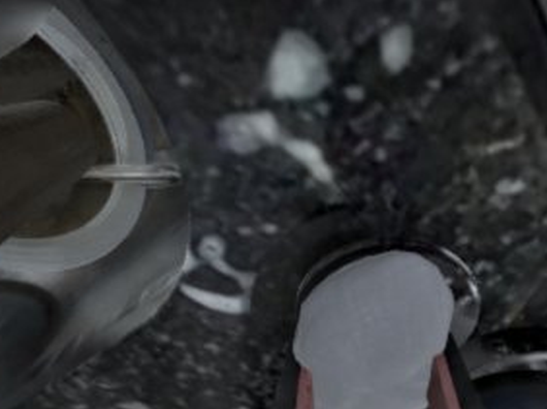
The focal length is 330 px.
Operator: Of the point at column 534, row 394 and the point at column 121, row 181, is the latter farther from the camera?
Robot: yes
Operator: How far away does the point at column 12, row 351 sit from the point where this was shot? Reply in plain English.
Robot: Depth: 294 millimeters.
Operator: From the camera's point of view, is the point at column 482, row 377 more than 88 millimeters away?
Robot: yes
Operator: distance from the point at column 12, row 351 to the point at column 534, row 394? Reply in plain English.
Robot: 329 millimeters
